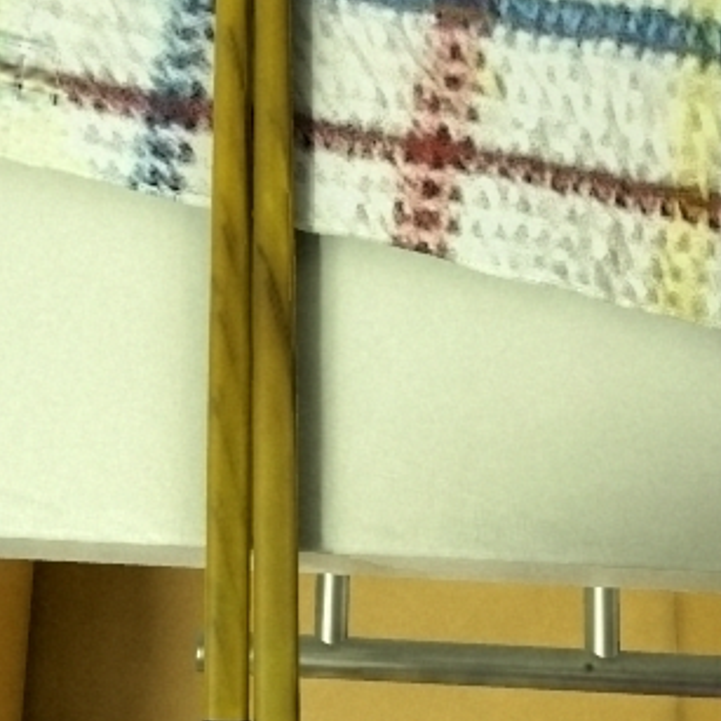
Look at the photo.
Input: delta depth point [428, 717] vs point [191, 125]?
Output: Something like 40.5 cm.
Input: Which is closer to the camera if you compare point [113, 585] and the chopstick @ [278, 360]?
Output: Looks like the chopstick @ [278, 360].
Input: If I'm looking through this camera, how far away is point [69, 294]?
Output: I'd say 18.6 cm.
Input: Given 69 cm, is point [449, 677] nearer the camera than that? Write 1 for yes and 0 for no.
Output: 1
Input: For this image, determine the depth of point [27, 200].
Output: Somewhere near 19.0 cm.
